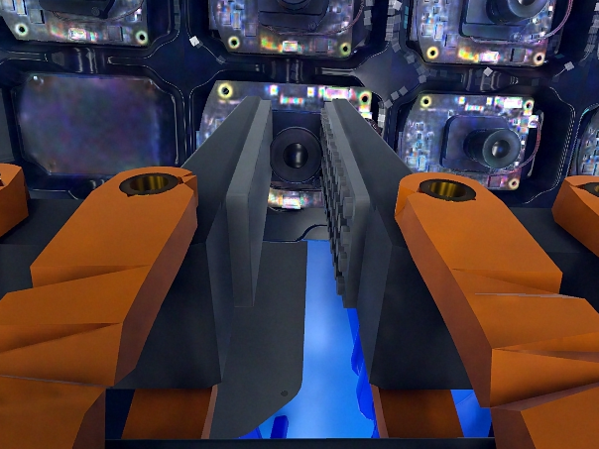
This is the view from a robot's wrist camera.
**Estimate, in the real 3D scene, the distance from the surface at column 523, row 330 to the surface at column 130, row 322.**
It comes to 25 millimetres.

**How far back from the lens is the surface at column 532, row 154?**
About 160 millimetres.

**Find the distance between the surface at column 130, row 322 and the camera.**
I'd estimate 25 millimetres.

